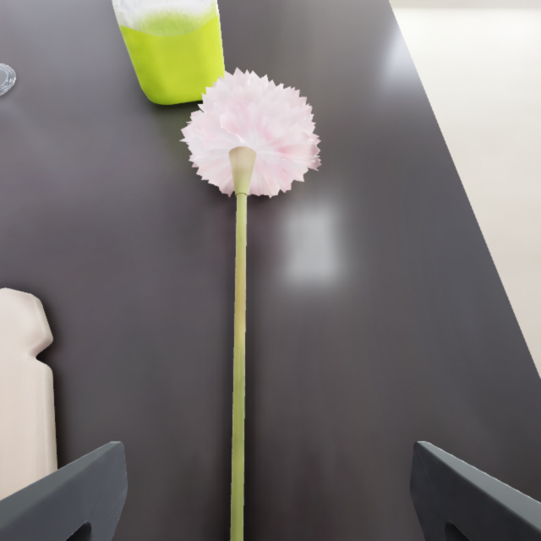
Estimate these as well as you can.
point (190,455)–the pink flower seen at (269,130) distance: 14.3 cm.
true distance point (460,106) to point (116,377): 179.9 cm.
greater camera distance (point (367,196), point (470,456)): Point (367,196).
